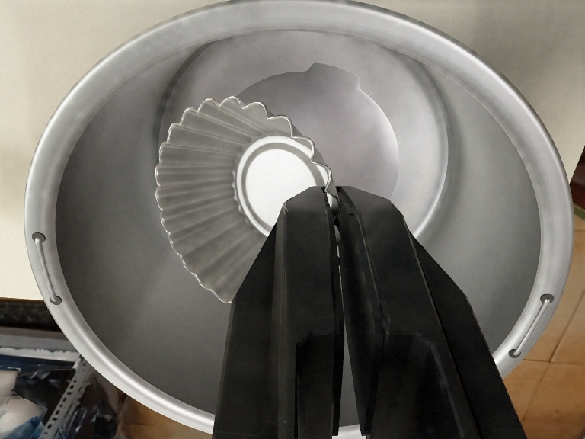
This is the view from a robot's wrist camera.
How far back from the lens is the point at <126, 122>?
Options: 0.065 m | 0.118 m | 0.215 m
0.215 m

How far back from the lens is the point at <542, 357>?
Options: 5.839 m | 3.684 m | 1.467 m | 2.325 m
1.467 m

How far back from the lens is the point at <254, 72>?
Options: 0.126 m | 0.522 m | 0.256 m
0.256 m

How far back from the lens is the point at <218, 304>?
Options: 0.469 m | 0.294 m
0.294 m

How far back from the lens is the point at <23, 200>?
Options: 0.151 m | 0.308 m | 0.628 m | 0.074 m
0.308 m

How far back from the lens is the point at <513, 205>?
Options: 0.137 m | 0.192 m | 0.270 m | 0.098 m
0.192 m

depth from camera for the point at <539, 115>
Options: 0.262 m | 1.147 m | 0.548 m | 0.125 m
0.262 m

